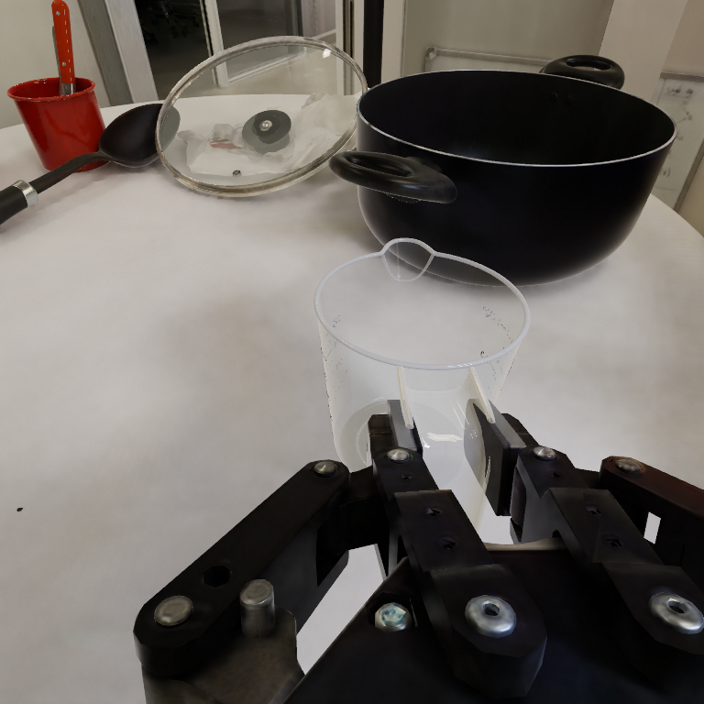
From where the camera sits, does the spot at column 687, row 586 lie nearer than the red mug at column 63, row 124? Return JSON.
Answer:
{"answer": true}
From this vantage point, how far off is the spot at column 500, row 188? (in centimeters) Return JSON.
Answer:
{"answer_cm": 32.3}
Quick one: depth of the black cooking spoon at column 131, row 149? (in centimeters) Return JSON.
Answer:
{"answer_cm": 59.6}
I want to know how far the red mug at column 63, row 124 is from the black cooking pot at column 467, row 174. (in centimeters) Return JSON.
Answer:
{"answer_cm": 45.5}
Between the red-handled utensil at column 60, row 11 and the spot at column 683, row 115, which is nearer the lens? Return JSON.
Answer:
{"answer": "red-handled utensil at column 60, row 11"}
